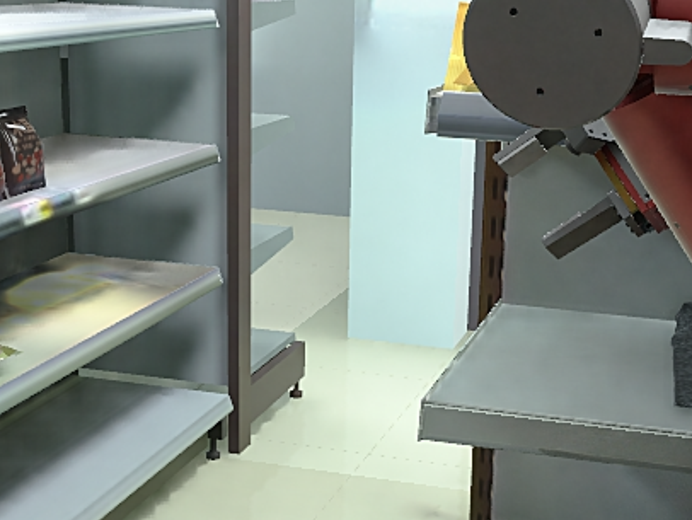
between the point at (x=474, y=462) and the point at (x=590, y=98) which is further from camera The point at (x=474, y=462), I'd say.
between the point at (x=43, y=473) and the point at (x=563, y=408) which is further from camera The point at (x=43, y=473), I'd say.
between the point at (x=50, y=495) and the point at (x=599, y=406) which is further from camera The point at (x=50, y=495), I'd say.
How far off is the point at (x=33, y=439) from whoever took this picture? I'd estimate 2.76m.
